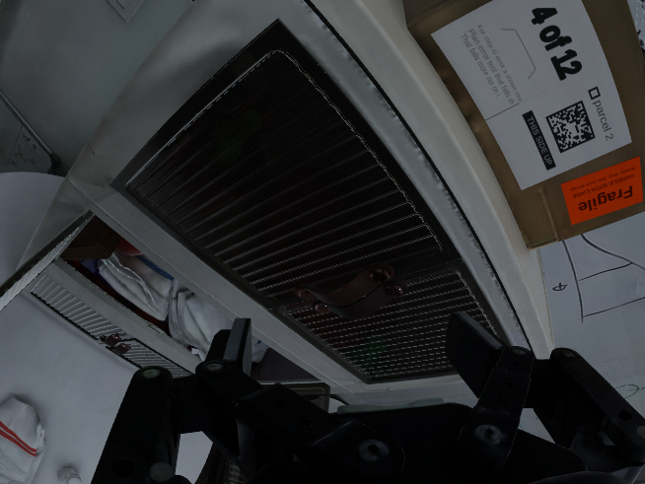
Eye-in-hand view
how far forward must the claw go to be level with the brown cardboard box at (586, 131)
Use mm. Return JSON.
=> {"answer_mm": 64}
Distance from the jaw tips to the white cabinet at (311, 168) along the approach axis (mm)? Return JSON.
=> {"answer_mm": 81}
How far are the fingers' ends from the spot at (210, 15) (mm)? Return JSON.
=> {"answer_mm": 165}
Could you tell me the side and height adjustment to line the gripper up with the white cabinet at (311, 168) (mm)? Return JSON. Use signs: + is right and down.
=> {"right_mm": -10, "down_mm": -69}
Is the spot at (248, 312) within 50 millimeters of the gripper's line of approach? Return JSON.
=> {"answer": false}
Which vertical adjustment, up or down in the camera picture, aims the jaws straight at the brown cardboard box at (586, 131)? Return JSON.
=> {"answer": "up"}
Where is the spot at (518, 149) vertically relative to where my hand is pointing, in the wrist camera image (mm)? Return JSON. Positive means down.
=> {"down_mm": -89}
Advance the TCP 410 millimeters along its approach direction: would it remain short of the spot at (248, 312)? Return JSON.
=> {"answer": false}
